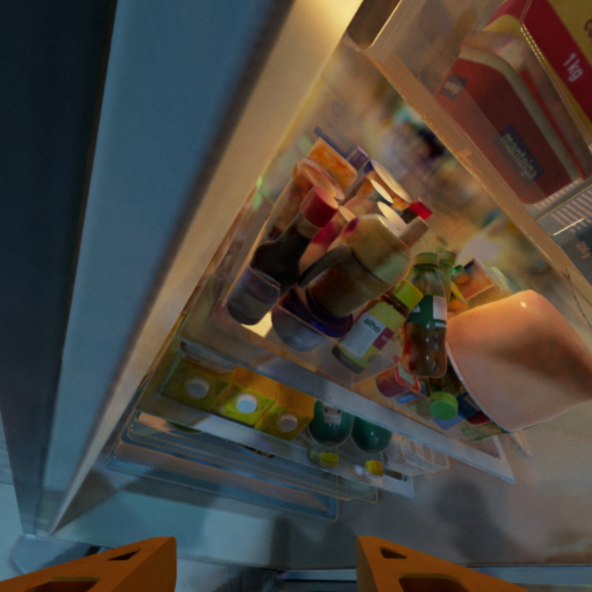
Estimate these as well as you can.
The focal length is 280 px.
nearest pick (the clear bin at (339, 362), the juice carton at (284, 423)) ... The clear bin
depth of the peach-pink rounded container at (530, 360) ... 27.2 cm
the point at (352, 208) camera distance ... 35.9 cm
